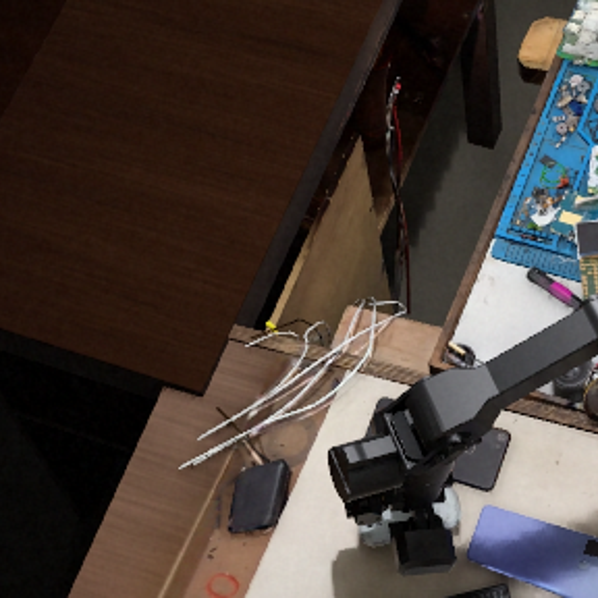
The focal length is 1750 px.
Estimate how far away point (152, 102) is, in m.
2.268
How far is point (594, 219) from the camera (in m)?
2.095
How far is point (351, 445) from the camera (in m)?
1.729
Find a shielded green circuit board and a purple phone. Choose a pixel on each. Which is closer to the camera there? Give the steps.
Shielded green circuit board: at (594, 23), depth ≈ 222.5 cm
Purple phone: at (497, 540), depth ≈ 192.2 cm
Compare the depths: 192.2 < 222.5
Answer: purple phone
